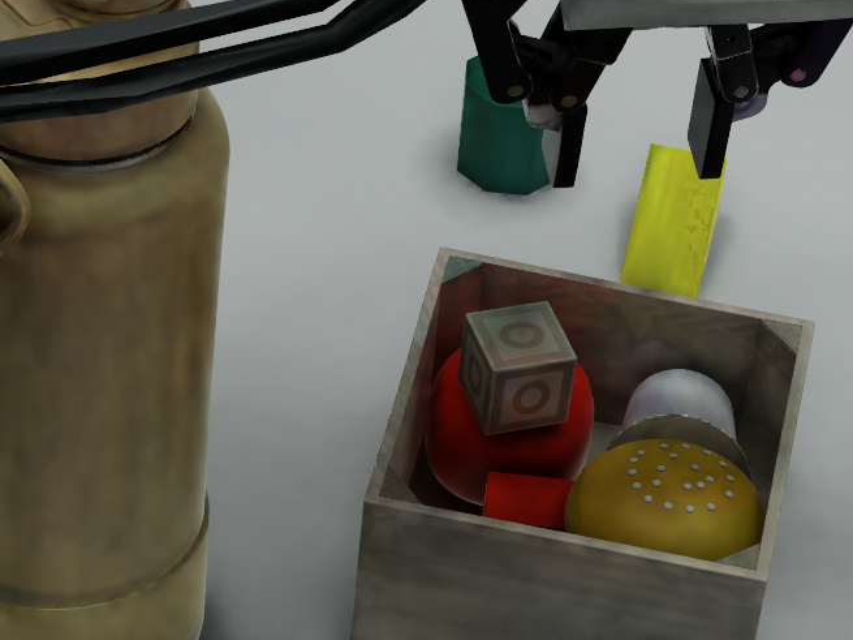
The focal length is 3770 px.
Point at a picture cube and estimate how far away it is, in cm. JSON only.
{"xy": [541, 361], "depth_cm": 121.9}
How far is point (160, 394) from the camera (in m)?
1.108
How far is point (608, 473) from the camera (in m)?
1.214
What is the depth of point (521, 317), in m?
1.234
